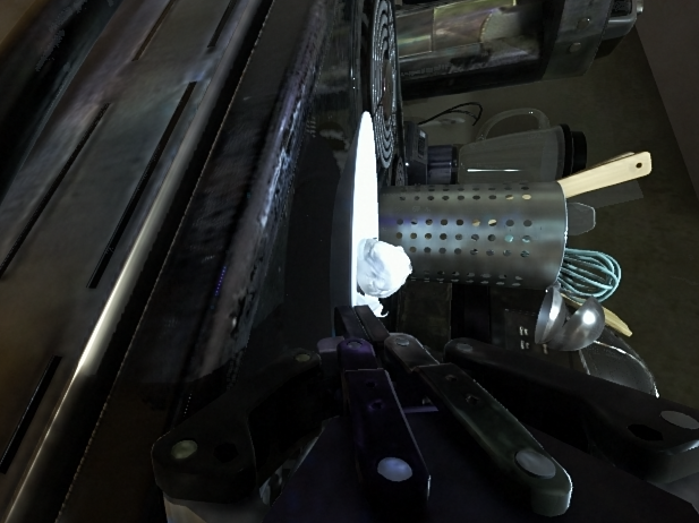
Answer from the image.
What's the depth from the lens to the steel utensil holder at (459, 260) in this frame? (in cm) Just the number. 42.3
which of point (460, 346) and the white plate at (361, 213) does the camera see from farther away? white plate at (361, 213)
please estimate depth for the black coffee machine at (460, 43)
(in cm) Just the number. 61.6
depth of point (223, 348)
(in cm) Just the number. 11.5
